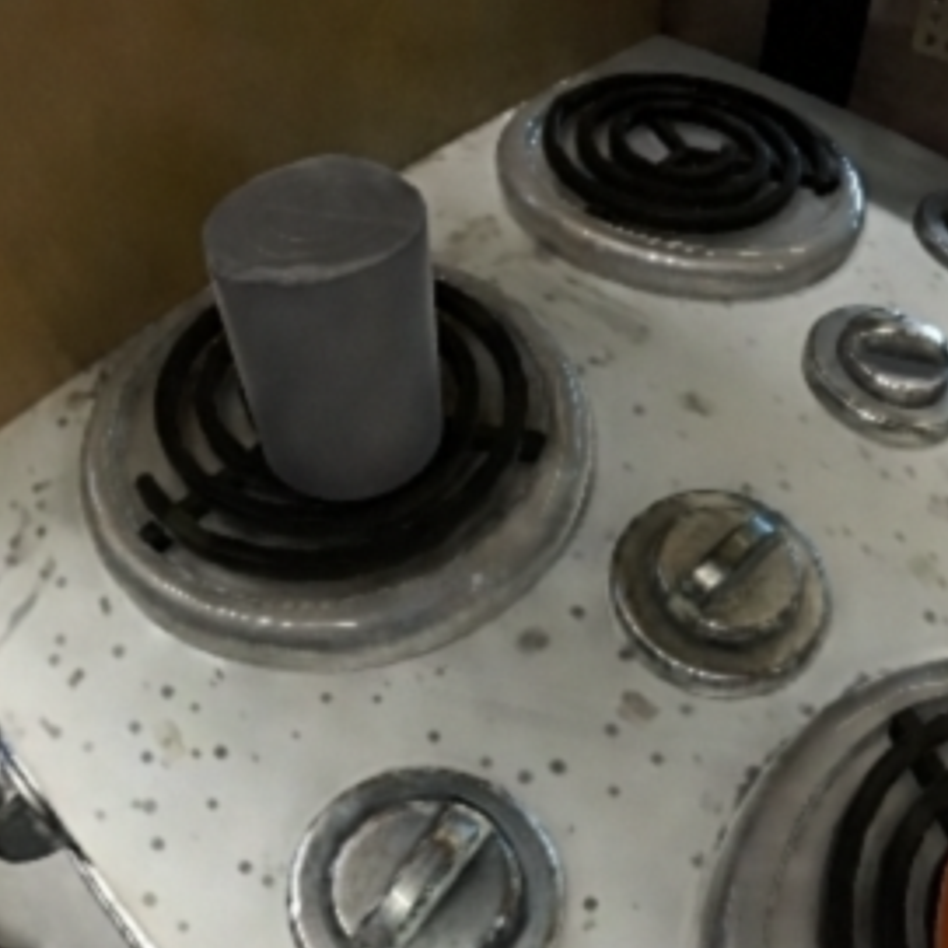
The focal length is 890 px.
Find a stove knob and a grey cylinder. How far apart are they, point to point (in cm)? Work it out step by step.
Stove knob: at (418, 858), depth ~ 14.4 cm
Grey cylinder: at (313, 302), depth ~ 15.2 cm
Gap in the image plane ~ 9.8 cm
Depth gap = 15.2 - 14.4 = 0.8 cm
Total distance = sqrt(gap in the image plane**2 + depth gap**2) = sqrt(9.8**2 + 0.8**2) = 9.8 cm
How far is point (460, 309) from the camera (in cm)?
23.5
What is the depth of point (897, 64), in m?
0.289
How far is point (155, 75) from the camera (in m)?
0.220
